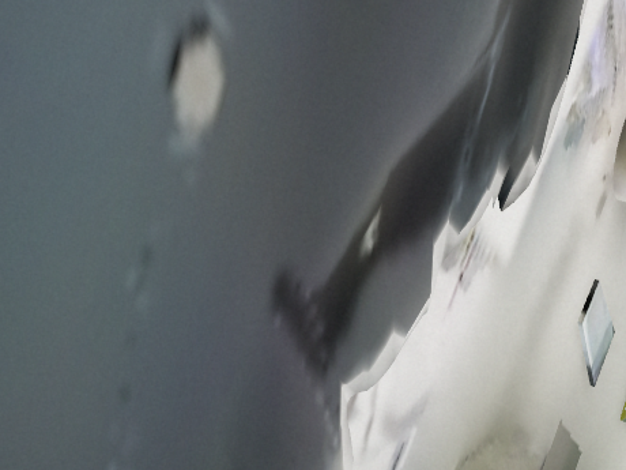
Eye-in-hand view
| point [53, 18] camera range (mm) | 183 |
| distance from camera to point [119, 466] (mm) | 234 |
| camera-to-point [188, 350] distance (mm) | 244 |
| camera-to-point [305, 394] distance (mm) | 299 |
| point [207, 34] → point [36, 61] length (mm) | 44 |
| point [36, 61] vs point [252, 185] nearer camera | point [36, 61] |
